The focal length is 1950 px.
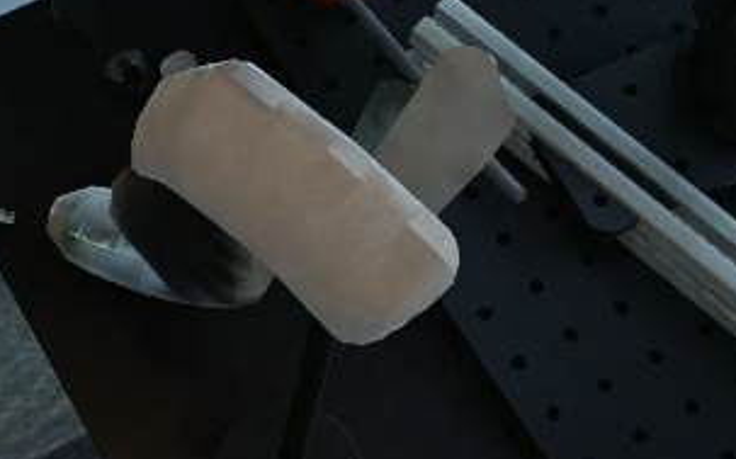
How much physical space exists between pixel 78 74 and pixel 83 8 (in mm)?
113

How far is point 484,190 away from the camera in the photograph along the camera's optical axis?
83.9cm

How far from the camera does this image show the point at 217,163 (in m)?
0.601

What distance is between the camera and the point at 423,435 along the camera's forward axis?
0.798m

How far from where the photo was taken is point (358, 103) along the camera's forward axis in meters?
0.852

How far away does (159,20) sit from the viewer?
87.3 centimetres

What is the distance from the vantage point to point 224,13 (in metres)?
0.878

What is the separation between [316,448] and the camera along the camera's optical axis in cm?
77.4

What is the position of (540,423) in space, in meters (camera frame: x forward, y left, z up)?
(0.794, -0.069, -0.078)

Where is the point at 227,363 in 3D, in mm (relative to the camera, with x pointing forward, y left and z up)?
(802, 58, -55)

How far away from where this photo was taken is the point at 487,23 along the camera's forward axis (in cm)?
84.8

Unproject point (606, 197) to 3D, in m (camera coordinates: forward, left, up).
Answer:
(0.819, -0.098, 0.013)

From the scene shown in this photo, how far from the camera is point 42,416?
1.662m
